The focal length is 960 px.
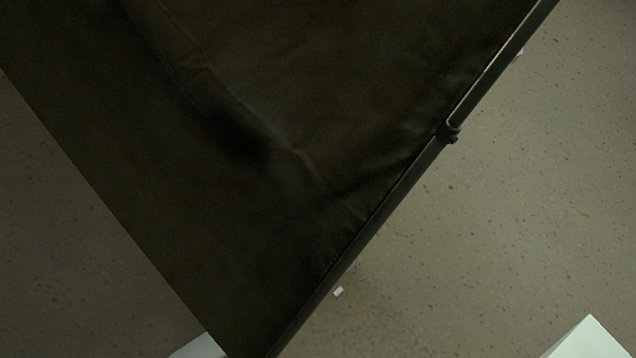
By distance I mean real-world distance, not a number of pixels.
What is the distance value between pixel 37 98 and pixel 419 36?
1.065 metres

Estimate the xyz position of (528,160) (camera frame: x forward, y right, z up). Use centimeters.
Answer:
(317.7, 69.3, 5.9)

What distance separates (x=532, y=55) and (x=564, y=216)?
0.740m

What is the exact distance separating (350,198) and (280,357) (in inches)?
39.18

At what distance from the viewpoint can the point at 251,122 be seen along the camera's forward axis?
154.2cm

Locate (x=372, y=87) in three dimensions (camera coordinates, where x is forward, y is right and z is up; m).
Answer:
(1.384, 0.078, 0.131)

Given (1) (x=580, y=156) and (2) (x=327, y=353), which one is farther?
(1) (x=580, y=156)

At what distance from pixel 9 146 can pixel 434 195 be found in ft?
4.053

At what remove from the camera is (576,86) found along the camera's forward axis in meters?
3.525

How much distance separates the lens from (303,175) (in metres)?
1.523

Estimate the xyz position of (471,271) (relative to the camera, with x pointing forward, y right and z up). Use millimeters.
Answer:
(2791, 444, -268)

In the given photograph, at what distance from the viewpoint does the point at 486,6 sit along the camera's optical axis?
1.215 meters

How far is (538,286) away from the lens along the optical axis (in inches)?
112.24

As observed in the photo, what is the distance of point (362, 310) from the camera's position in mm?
2567

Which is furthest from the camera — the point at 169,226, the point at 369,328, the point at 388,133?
the point at 369,328

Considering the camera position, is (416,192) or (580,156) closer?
(416,192)

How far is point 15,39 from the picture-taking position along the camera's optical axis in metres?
2.041

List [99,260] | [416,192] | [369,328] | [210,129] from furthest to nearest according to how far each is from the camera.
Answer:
[416,192]
[369,328]
[99,260]
[210,129]

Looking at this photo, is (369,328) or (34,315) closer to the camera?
(34,315)

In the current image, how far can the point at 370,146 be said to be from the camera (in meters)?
1.424

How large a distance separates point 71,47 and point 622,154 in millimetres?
2162

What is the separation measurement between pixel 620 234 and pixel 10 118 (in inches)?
75.24

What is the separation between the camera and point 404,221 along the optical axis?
2.813m
